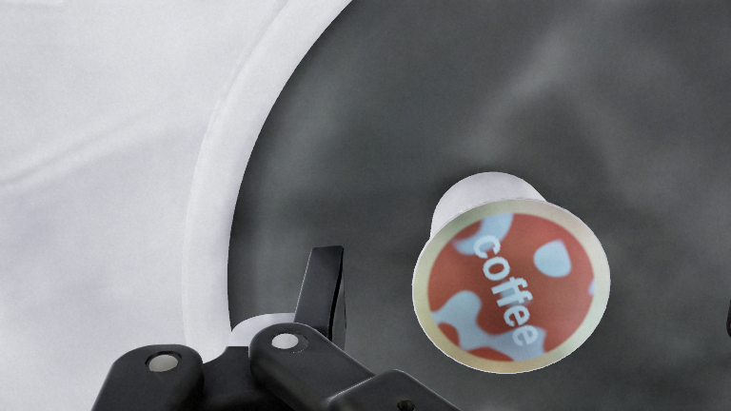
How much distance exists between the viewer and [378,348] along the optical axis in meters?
0.240

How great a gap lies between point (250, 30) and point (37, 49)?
0.389ft

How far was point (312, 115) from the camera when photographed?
0.212m

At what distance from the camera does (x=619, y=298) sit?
22.9 centimetres

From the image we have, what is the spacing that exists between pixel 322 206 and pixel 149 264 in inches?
9.32

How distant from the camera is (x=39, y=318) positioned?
44.1 centimetres

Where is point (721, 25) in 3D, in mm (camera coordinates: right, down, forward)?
(101, -51, 198)

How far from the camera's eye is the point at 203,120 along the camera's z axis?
393 millimetres

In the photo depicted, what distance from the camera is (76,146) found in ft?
1.315

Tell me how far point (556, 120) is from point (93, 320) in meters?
0.338

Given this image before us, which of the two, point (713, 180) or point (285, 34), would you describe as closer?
point (285, 34)

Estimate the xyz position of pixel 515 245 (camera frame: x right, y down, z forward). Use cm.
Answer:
(3.8, 1.0, 17.7)

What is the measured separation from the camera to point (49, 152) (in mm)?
403

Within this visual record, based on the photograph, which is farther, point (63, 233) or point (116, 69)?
point (63, 233)

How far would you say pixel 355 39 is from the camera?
0.204 metres

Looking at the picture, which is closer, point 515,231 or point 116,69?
point 515,231

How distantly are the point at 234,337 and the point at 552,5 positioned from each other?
133 mm
